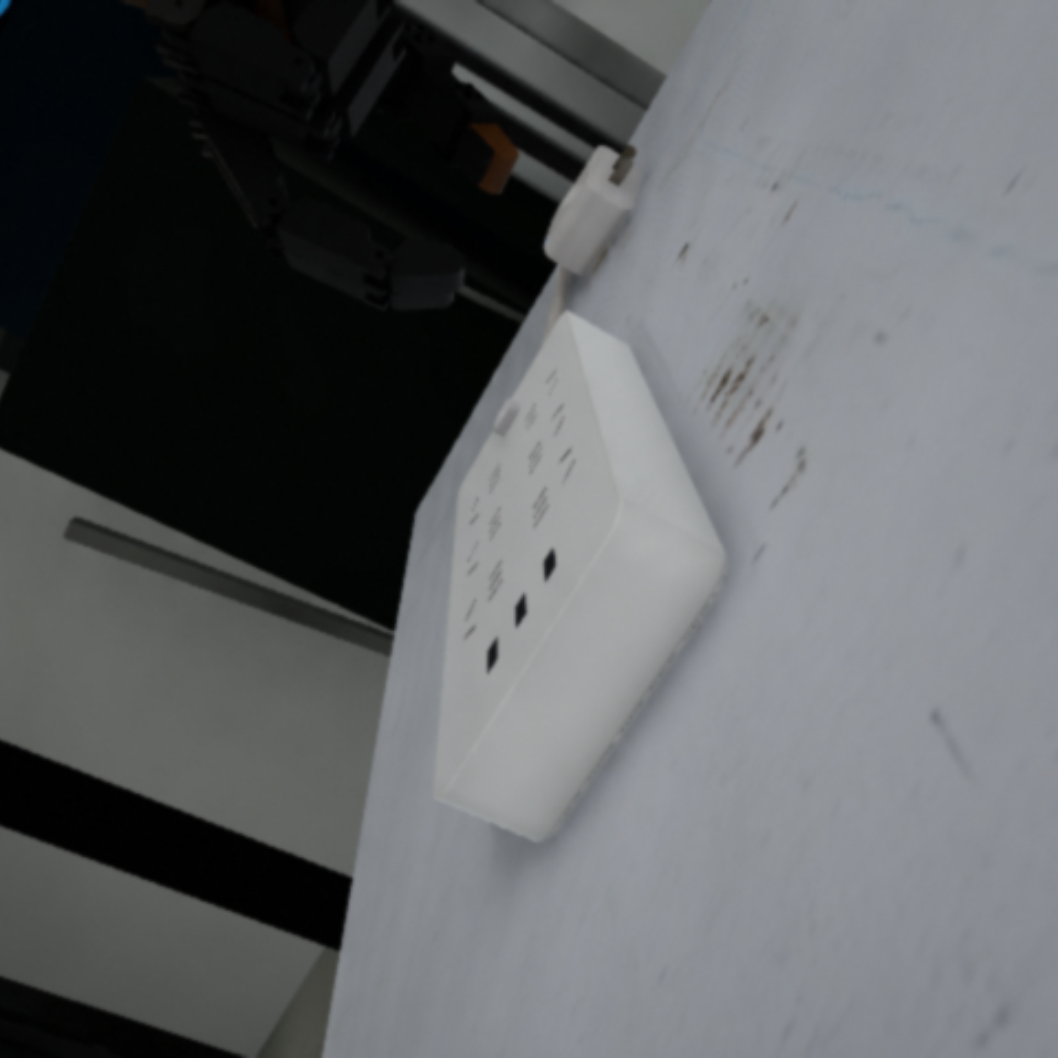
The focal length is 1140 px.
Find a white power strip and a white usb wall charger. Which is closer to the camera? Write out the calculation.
White power strip: pixel (567, 481), depth ≈ 29.5 cm
White usb wall charger: pixel (605, 203), depth ≈ 56.8 cm
Depths: 29.5 < 56.8
Closer: white power strip
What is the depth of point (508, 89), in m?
2.335
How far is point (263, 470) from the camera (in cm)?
225.4
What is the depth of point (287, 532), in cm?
231.7
